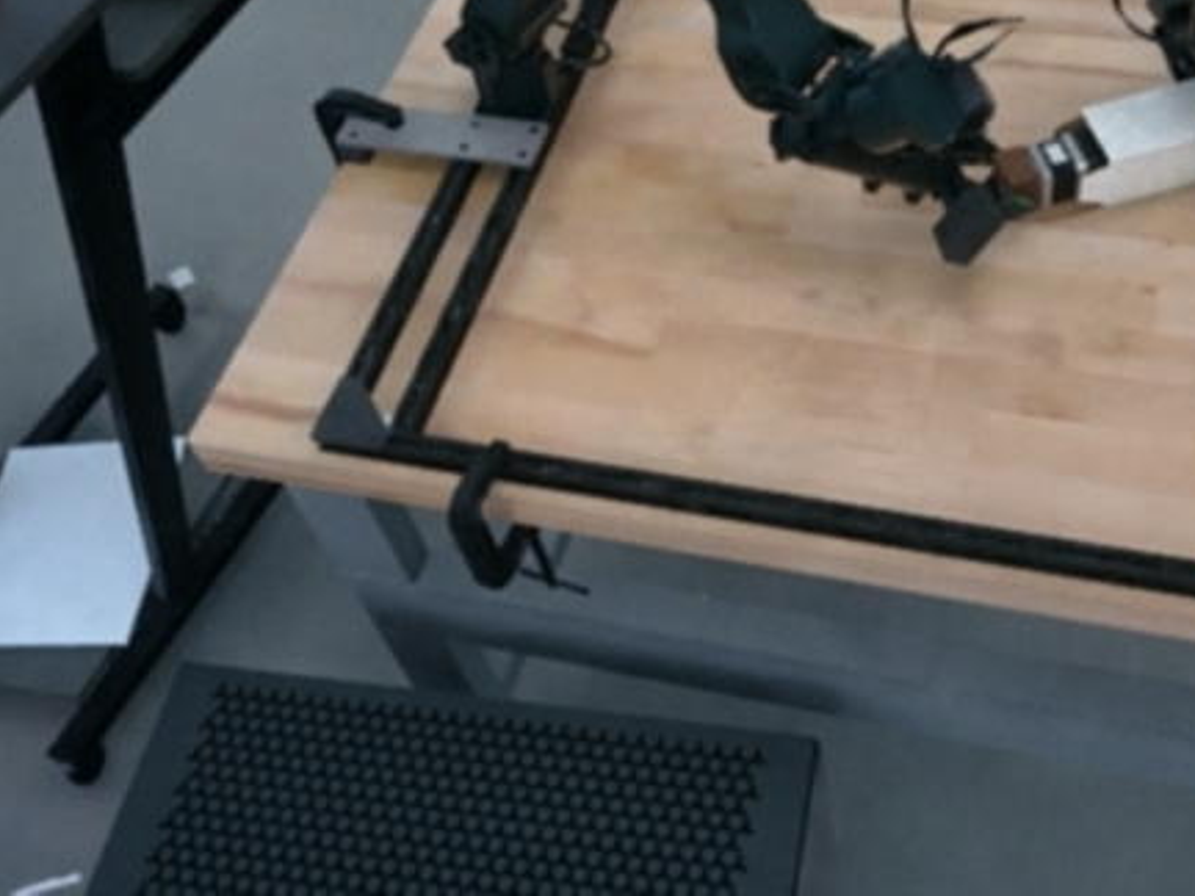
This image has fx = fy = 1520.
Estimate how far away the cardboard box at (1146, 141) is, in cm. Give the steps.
Physical size: about 8.1 cm
Edge pixels: (1133, 94), (1160, 190)
Size in pixels = sqrt((1160 - 1133)^2 + (190 - 94)^2) = 100 px
Depth = focal length * physical size / size in pixels = 1520 * 8.1 / 100 = 123.1 cm
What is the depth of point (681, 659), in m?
1.39
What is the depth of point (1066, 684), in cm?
128.6
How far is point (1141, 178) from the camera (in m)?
1.22
